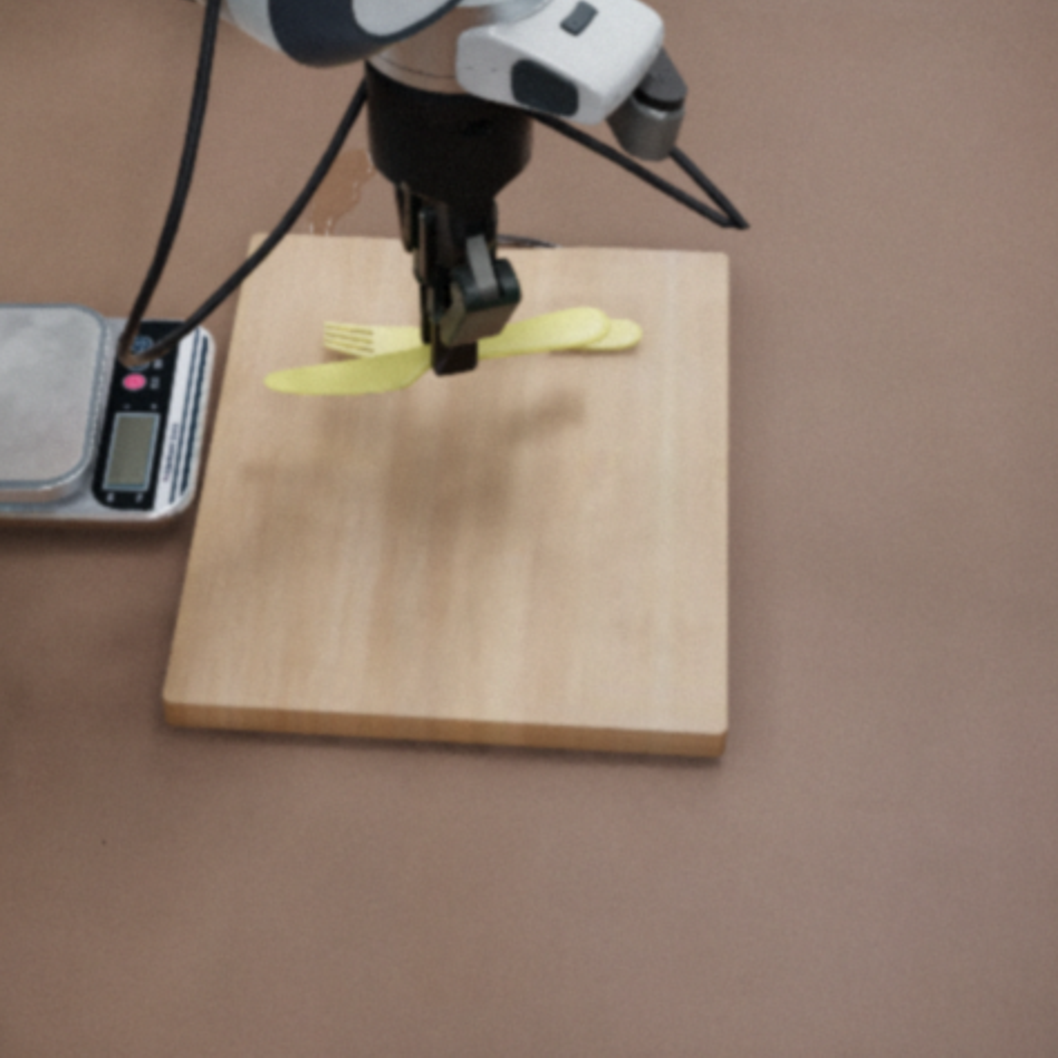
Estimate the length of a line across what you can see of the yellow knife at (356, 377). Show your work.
Actual size: about 7.5 cm
Edges: (279, 391), (430, 364)
Size in the image = sqrt((430 - 279)^2 + (391 - 364)^2) = 153 px
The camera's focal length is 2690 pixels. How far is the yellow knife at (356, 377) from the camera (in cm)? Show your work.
Distance from the camera = focal length * actual size / size in the image = 2690 * 7.5 / 153 = 131.9 cm
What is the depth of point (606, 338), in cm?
137.9
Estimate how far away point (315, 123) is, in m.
1.548
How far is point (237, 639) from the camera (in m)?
1.250
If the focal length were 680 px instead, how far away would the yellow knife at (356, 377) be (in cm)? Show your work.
Distance from the camera = focal length * actual size / size in the image = 680 * 7.5 / 153 = 33.3 cm
